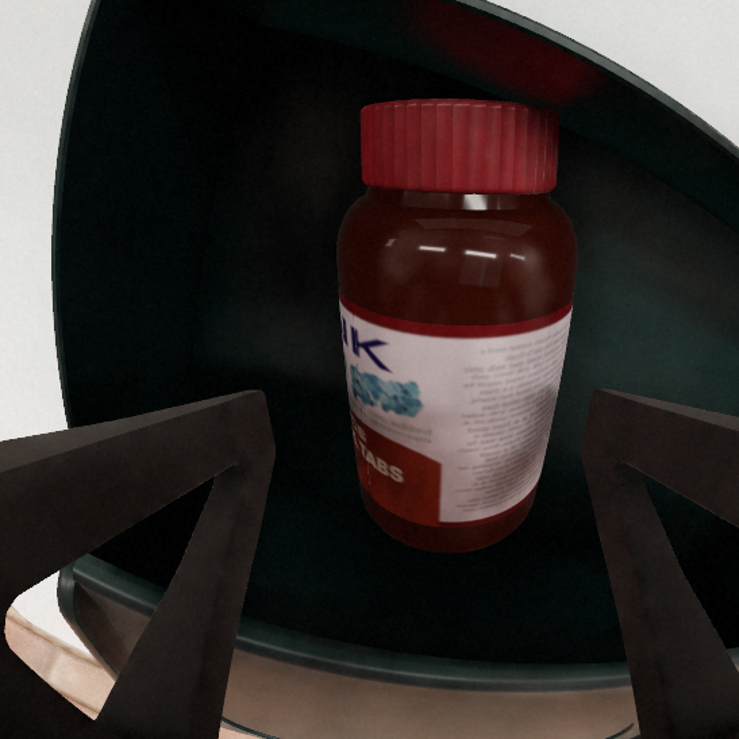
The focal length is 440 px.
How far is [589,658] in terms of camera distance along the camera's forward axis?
0.362 feet

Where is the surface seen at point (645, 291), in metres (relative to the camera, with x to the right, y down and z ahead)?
(0.072, -0.021, 0.098)

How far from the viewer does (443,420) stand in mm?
71

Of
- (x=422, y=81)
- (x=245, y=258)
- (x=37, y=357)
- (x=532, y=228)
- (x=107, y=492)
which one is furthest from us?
(x=37, y=357)

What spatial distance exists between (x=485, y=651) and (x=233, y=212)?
142 millimetres

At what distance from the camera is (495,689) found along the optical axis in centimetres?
8.1

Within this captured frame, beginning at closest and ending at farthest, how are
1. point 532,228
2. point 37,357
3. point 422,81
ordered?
1. point 532,228
2. point 422,81
3. point 37,357

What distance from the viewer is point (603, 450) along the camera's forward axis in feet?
0.21

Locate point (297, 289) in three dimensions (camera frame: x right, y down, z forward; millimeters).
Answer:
(-19, -20, 110)

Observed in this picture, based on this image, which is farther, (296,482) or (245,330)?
(296,482)

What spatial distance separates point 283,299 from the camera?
112mm

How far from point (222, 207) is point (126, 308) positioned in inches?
1.52

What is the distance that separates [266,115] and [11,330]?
139 millimetres

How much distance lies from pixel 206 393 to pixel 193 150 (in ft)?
0.25

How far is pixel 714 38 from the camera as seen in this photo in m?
0.06

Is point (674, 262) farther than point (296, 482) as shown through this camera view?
No

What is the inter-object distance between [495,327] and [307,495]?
107 mm

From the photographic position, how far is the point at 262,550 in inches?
4.88

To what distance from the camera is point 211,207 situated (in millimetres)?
101

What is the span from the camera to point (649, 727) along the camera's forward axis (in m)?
0.04

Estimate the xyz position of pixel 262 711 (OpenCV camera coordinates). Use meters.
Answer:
(-0.039, 0.112, 0.111)

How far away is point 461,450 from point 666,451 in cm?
3.5

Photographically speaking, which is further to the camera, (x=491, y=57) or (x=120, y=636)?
(x=120, y=636)
